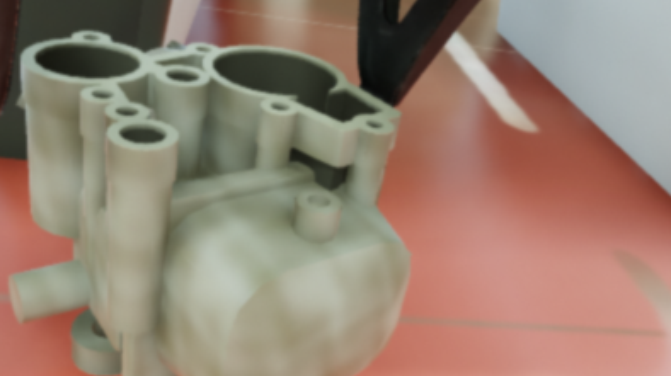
The spot at <222, 308> vs the spot at <193, 82>, which is nearer the lens? -> The spot at <222, 308>.
How far away does the spot at <19, 133> sit from the point where this was shot? -> 9.7 inches.
Measure how much further back the spot at <530, 41> is relative to the spot at <137, 113>. -> 13.1 inches.
